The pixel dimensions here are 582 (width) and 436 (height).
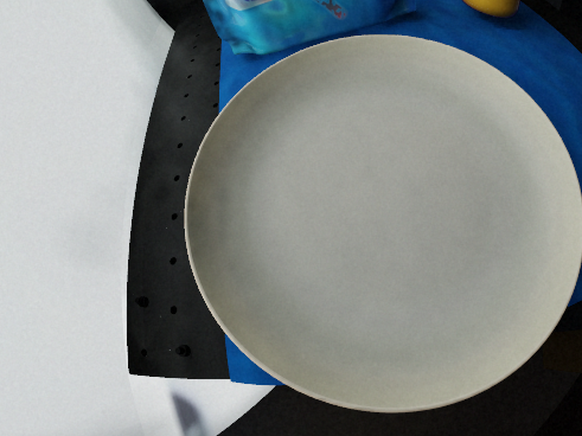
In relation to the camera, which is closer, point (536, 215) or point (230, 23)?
point (536, 215)

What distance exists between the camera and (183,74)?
0.239 m

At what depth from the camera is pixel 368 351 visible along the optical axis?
0.352ft

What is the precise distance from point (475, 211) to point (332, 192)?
76 millimetres

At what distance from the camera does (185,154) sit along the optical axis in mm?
190

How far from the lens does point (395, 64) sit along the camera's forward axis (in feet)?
0.514

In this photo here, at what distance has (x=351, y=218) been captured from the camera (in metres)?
0.136

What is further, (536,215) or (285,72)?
(285,72)

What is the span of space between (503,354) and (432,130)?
0.121 metres

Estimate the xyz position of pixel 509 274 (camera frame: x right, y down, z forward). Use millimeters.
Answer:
(103, 26, 103)

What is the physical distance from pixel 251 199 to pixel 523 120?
0.538 ft

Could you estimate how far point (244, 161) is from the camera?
161 millimetres

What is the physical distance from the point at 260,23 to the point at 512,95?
18.0 centimetres

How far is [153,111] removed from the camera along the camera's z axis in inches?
8.91

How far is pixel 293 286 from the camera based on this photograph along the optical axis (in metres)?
0.130

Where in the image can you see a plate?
[424,276]

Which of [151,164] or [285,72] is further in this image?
[151,164]

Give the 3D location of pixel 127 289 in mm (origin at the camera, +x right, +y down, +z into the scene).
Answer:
(-107, 47, 159)
